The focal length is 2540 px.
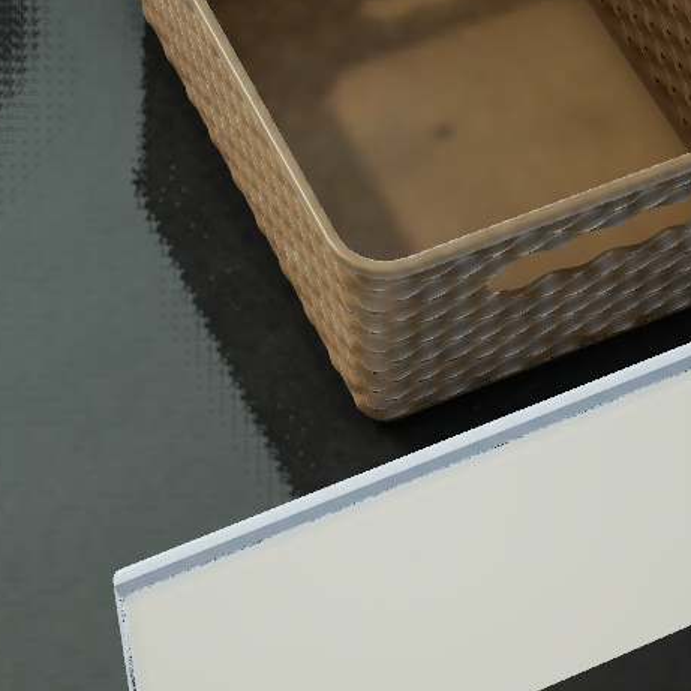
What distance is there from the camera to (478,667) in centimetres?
43.4

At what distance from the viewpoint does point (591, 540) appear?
414 millimetres

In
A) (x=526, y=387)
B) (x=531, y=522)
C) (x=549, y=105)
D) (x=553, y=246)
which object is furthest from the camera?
(x=549, y=105)

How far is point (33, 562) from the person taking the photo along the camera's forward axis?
0.839 metres

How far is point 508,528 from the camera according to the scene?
1.304 ft

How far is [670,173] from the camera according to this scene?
798 millimetres

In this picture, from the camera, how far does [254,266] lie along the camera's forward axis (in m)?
0.907

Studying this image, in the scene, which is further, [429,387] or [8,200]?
[8,200]

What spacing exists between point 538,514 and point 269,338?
1.626 ft

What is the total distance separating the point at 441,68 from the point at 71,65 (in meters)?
0.140

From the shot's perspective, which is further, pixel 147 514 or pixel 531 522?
pixel 147 514

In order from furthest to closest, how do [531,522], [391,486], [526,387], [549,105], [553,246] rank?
[549,105], [526,387], [553,246], [531,522], [391,486]

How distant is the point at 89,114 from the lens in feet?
3.106

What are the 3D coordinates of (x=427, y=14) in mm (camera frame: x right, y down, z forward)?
(31, -126, 972)

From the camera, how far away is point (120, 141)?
36.99 inches

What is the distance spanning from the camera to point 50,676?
0.816 meters

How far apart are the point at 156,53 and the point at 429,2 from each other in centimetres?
10.6

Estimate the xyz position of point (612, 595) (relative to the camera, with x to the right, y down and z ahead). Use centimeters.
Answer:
(4.6, 4.3, 43.5)

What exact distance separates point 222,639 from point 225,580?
0.017 meters

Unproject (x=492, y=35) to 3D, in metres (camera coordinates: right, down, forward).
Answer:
(0.056, -0.118, 0.966)

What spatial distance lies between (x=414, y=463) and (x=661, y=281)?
19.70 inches

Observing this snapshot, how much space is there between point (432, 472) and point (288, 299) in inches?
20.74

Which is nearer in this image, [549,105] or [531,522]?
[531,522]
